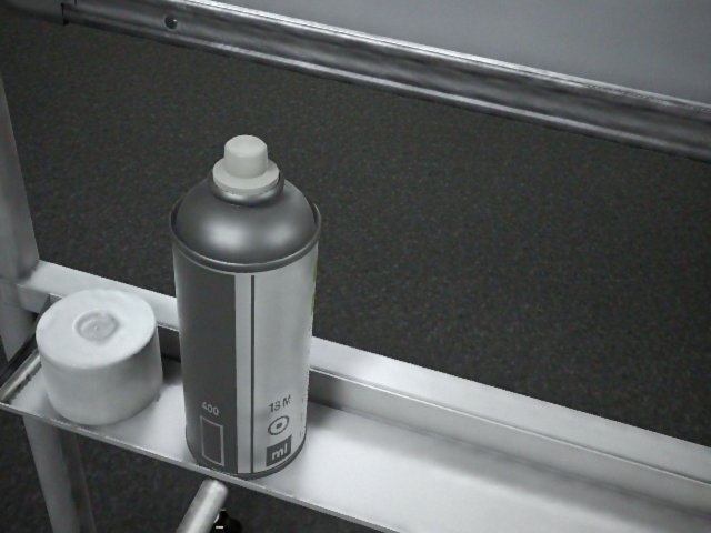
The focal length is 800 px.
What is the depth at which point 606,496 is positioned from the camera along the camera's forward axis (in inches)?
16.91

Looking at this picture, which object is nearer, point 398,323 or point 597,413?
point 597,413

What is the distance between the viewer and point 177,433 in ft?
1.437

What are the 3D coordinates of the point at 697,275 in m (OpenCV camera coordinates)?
(0.727, 0.020, 1.697)

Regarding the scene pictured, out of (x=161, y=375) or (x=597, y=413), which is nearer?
(x=161, y=375)

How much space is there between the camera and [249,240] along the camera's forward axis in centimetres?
32.7

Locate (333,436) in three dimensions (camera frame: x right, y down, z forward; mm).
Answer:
(-12, 95, 445)

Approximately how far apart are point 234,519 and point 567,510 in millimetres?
760

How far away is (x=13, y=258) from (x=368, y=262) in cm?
117.4

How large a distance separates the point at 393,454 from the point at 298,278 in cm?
14.3

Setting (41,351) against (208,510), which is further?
(208,510)

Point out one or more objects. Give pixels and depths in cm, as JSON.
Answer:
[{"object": "spray can", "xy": [221, 242], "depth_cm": 32.7}, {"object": "white roll", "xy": [87, 361], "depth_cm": 41.1}]

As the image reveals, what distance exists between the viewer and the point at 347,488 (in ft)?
1.378

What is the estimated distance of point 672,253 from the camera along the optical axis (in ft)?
5.749

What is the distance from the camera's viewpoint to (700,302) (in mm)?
1628

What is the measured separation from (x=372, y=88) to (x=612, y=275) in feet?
4.733

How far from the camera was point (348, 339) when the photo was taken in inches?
57.10

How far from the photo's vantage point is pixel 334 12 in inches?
12.71
